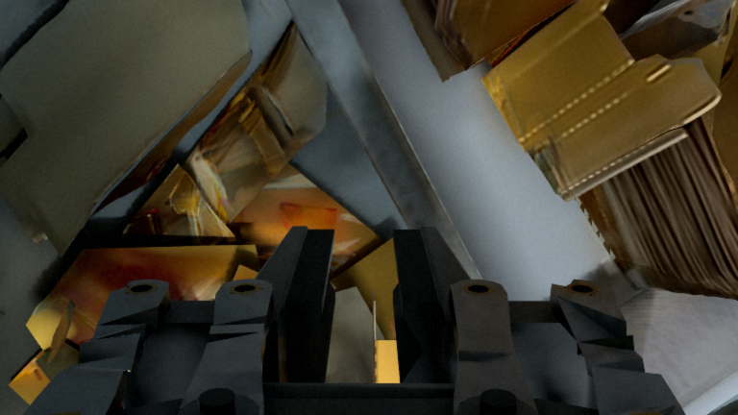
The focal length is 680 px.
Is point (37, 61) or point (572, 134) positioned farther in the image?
point (572, 134)

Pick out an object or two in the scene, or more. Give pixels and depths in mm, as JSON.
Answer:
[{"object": "printed carton blank", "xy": [259, 134], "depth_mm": 325}, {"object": "flattened grey carton", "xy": [163, 50], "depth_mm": 295}]

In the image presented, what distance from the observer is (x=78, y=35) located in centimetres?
29.4

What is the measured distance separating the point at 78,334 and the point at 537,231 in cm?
25.0

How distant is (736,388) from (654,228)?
0.298 feet

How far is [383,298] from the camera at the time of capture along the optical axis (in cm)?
36.6

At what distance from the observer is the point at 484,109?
0.364 meters

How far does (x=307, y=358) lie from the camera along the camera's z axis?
0.465 ft

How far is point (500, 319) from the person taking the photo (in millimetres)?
116

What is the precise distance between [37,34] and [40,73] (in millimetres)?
17

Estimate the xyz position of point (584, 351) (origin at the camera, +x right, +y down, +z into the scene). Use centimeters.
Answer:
(3.5, 2.3, 10.9)

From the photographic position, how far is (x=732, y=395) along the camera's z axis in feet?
1.145

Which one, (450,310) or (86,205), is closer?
(450,310)

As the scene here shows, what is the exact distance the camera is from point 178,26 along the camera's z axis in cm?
29.4

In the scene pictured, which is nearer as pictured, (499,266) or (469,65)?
(469,65)

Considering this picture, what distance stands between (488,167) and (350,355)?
0.415 ft

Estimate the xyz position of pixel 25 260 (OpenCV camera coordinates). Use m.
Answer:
(-0.165, 0.026, 0.325)

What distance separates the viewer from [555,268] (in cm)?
40.1
